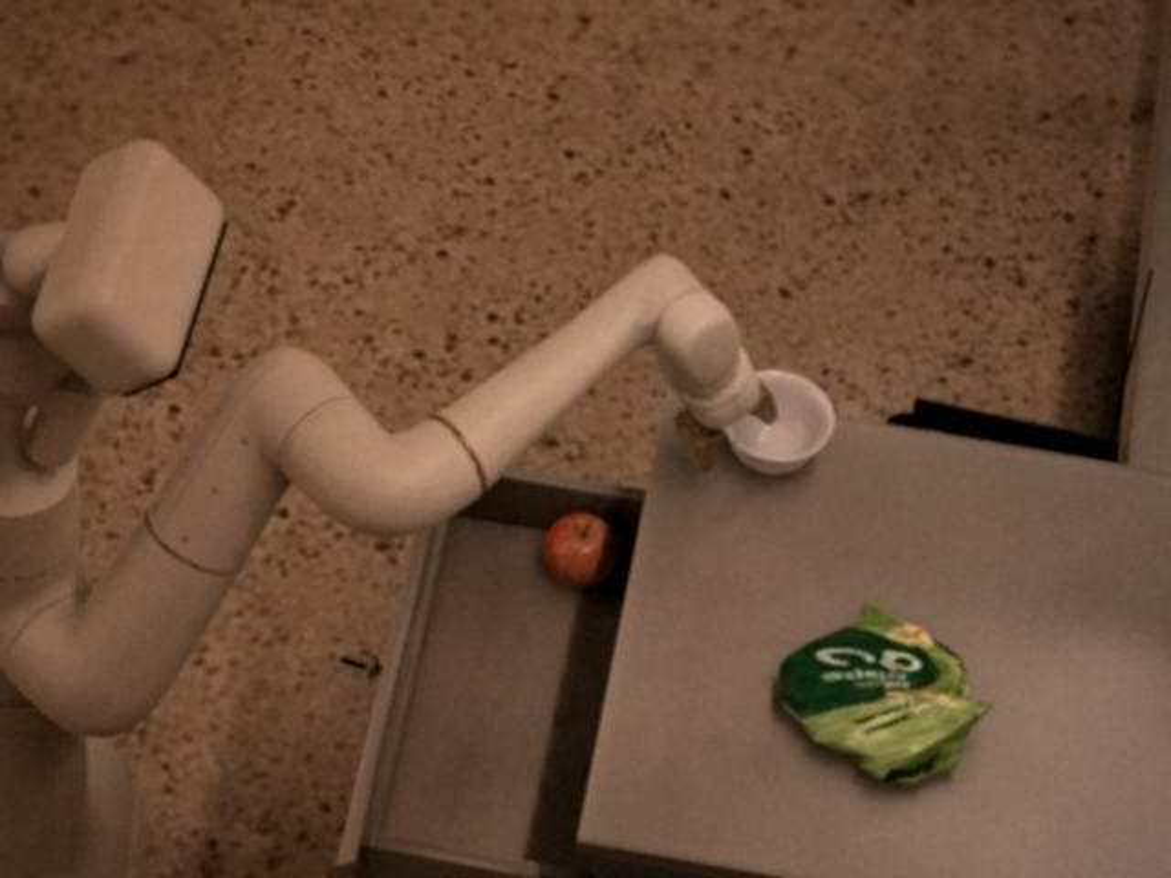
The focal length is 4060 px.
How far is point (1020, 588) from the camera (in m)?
4.279
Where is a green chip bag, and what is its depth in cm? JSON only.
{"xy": [895, 686], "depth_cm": 411.6}
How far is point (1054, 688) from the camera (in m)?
4.201
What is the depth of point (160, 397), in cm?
536.1
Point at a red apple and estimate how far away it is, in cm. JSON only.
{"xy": [586, 562], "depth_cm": 446.6}
